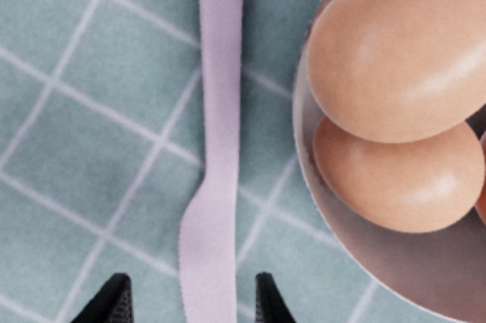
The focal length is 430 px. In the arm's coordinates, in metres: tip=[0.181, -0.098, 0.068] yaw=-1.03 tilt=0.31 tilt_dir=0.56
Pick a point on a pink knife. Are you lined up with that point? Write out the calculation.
Pink knife: pixel (197, 242)
Where the gripper would land: (201, 267)
Gap right in the picture ≈ -0.002 m
Gap up in the picture ≈ 0.009 m
Picture right, in the arm's axes = (cos(yaw), sin(yaw)) = (cos(-1.03), sin(-1.03)) = (0.515, -0.857)
Picture up, in the arm's axes = (-sin(yaw), cos(yaw)) = (0.857, 0.515)
Move = gap right · picture right + gap up · picture up = -0.002 · (0.515, -0.857) + 0.009 · (0.857, 0.515) = (0.007, 0.006) m
Target = tip + move = (0.181, -0.098) + (0.007, 0.006) = (0.188, -0.092) m
Length of the move = √(0.007² + 0.006²) = 0.009 m
Lined up (within 0.02 m)? 0.009 < 0.02, so yes
